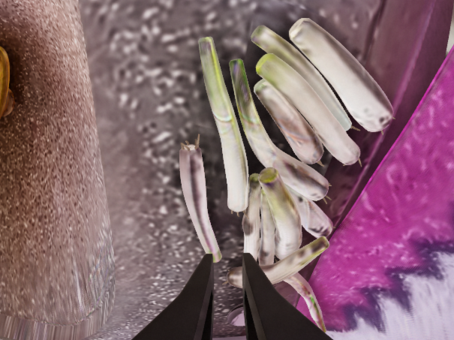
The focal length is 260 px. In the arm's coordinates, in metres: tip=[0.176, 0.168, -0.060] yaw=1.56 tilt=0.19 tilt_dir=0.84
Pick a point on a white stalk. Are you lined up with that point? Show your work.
White stalk: pixel (282, 274)
Going straight down, the gripper lands at: (219, 221)
Gap right in the image ≈ 0.029 m
Gap up in the image ≈ -0.023 m
Image right, in the arm's axes = (cos(yaw), sin(yaw)) = (cos(1.56), sin(1.56)) = (0.011, 1.000)
Image up, in the arm's axes = (-sin(yaw), cos(yaw)) = (-1.000, 0.011)
Move = gap right * image right + gap up * image up = 0.029 * (0.011, 1.000) + (-0.023) * (-1.000, 0.011) = (0.023, 0.029) m
New position = tip + move = (0.176, 0.168) + (0.023, 0.029) = (0.199, 0.197) m
Length of the move = sqrt(0.023^2 + 0.029^2) = 0.037 m
Lined up (within 0.02 m)? 0.037 >= 0.02, so no
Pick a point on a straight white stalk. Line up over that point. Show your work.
Straight white stalk: pixel (211, 64)
Going straight down, the gripper lands at: (219, 221)
Gap right in the image ≈ -0.002 m
Gap up in the image ≈ 0.076 m
Image right, in the arm's axes = (cos(yaw), sin(yaw)) = (cos(1.56), sin(1.56)) = (0.011, 1.000)
Image up, in the arm's axes = (-sin(yaw), cos(yaw)) = (-1.000, 0.011)
Move = gap right * image right + gap up * image up = -0.002 * (0.011, 1.000) + 0.076 * (-1.000, 0.011) = (-0.076, -0.001) m
New position = tip + move = (0.176, 0.168) + (-0.076, -0.001) = (0.100, 0.167) m
Length of the move = sqrt((-0.076)^2 + (-0.001)^2) = 0.076 m
Lined up already (within 0.02 m)? 0.076 >= 0.02, so no
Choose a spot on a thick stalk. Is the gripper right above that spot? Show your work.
Thick stalk: pixel (308, 34)
Going straight down, the gripper lands at: (219, 221)
Gap right in the image ≈ 0.030 m
Gap up in the image ≈ 0.087 m
Image right, in the arm's axes = (cos(yaw), sin(yaw)) = (cos(1.56), sin(1.56)) = (0.011, 1.000)
Image up, in the arm's axes = (-sin(yaw), cos(yaw)) = (-1.000, 0.011)
Move = gap right * image right + gap up * image up = 0.030 * (0.011, 1.000) + 0.087 * (-1.000, 0.011) = (-0.087, 0.031) m
New position = tip + move = (0.176, 0.168) + (-0.087, 0.031) = (0.089, 0.199) m
Length of the move = sqrt((-0.087)^2 + 0.031^2) = 0.092 m
Lined up (within 0.02 m)? 0.092 >= 0.02, so no
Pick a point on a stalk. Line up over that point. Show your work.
Stalk: pixel (286, 82)
Going straight down, the gripper lands at: (219, 221)
Gap right in the image ≈ 0.023 m
Gap up in the image ≈ 0.070 m
Image right, in the arm's axes = (cos(yaw), sin(yaw)) = (cos(1.56), sin(1.56)) = (0.011, 1.000)
Image up, in the arm's axes = (-sin(yaw), cos(yaw)) = (-1.000, 0.011)
Move = gap right * image right + gap up * image up = 0.023 * (0.011, 1.000) + 0.070 * (-1.000, 0.011) = (-0.070, 0.024) m
New position = tip + move = (0.176, 0.168) + (-0.070, 0.024) = (0.106, 0.192) m
Length of the move = sqrt((-0.070)^2 + 0.024^2) = 0.074 m
Lined up already (within 0.02 m)? 0.074 >= 0.02, so no
